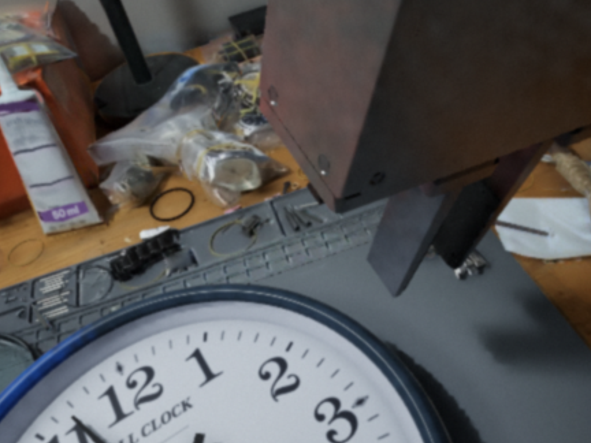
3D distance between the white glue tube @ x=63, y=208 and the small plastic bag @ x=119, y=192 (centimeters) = 4
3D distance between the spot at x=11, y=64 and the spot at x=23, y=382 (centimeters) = 24
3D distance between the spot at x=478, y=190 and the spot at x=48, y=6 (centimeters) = 44
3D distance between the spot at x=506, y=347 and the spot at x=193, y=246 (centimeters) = 22
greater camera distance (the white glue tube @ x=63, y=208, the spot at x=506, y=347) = white glue tube @ x=63, y=208
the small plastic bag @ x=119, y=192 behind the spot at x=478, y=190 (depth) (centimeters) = 20
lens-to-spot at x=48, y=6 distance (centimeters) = 49
